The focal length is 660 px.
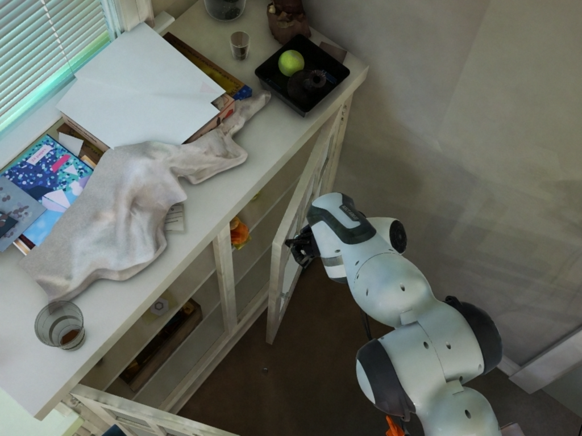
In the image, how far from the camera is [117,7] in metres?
1.454

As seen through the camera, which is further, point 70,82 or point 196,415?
point 196,415

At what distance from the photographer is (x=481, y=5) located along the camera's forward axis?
131.1 centimetres

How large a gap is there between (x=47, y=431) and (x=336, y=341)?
124.5 centimetres

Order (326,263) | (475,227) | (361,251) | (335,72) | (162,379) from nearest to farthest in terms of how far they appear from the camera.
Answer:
(361,251) < (326,263) < (335,72) < (475,227) < (162,379)

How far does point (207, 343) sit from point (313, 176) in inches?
36.32

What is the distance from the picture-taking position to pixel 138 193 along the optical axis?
4.526 ft

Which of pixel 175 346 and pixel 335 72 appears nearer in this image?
pixel 335 72

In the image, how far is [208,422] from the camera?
7.586 ft

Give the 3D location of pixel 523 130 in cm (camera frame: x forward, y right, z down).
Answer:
(149.0, 52.8, -19.9)

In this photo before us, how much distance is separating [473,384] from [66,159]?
5.610 feet

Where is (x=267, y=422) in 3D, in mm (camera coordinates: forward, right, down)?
(2326, -84, 724)

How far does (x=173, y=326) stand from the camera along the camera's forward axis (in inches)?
76.83

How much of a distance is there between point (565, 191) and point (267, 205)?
2.637ft

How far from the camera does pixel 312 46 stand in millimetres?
1633

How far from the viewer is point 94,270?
1349 millimetres

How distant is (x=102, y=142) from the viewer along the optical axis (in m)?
1.411
